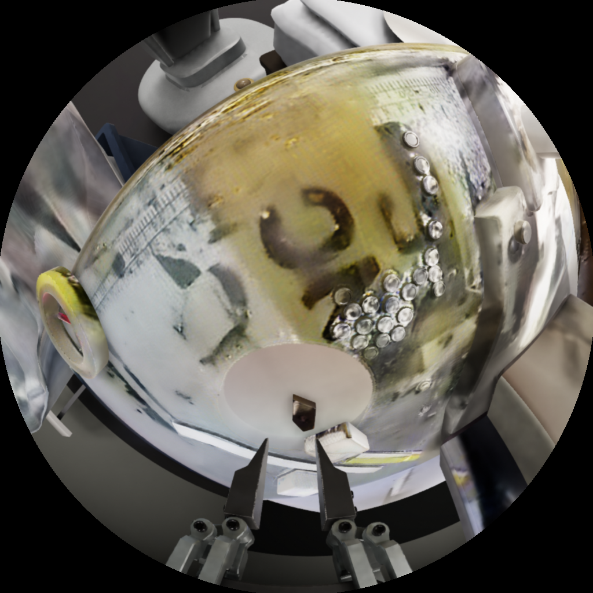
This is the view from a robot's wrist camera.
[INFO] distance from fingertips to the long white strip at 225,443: 114 mm
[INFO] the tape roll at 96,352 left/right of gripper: left
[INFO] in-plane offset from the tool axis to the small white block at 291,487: 3 mm left and 162 mm down
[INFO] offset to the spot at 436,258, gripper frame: 83 mm right, 112 mm up and 6 mm forward
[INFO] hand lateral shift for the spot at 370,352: 50 mm right
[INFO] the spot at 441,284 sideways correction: 91 mm right
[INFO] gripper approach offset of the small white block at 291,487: 54 mm
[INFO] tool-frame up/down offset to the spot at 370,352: 52 mm up
